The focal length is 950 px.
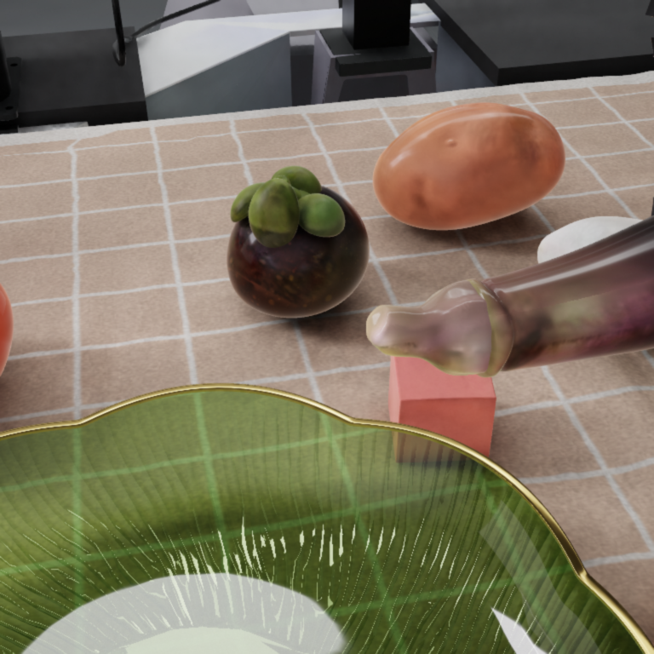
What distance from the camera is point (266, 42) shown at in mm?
722

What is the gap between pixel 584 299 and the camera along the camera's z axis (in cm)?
25.7

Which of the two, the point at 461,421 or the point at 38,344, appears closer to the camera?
the point at 461,421

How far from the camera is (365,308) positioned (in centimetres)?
43.2

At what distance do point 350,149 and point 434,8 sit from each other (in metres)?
0.268

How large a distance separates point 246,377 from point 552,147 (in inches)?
7.31

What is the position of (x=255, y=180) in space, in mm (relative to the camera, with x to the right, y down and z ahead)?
(-40, -81, 528)

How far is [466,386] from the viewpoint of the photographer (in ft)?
1.103

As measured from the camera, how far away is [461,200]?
0.447 m

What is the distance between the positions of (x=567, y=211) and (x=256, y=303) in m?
0.189

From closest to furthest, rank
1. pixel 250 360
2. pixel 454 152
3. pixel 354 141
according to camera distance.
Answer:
pixel 250 360 → pixel 454 152 → pixel 354 141

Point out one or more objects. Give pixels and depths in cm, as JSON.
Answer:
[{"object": "purple eggplant", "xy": [619, 278], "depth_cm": 26.0}, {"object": "mangosteen", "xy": [300, 239], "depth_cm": 39.0}, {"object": "potato", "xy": [471, 140], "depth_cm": 44.3}]

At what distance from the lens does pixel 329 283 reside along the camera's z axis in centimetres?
39.8

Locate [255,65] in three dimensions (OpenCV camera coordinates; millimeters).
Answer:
(-54, -199, 722)

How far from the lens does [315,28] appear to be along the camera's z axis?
74.3 centimetres

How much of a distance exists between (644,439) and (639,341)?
4.22 inches

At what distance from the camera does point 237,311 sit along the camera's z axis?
432 mm
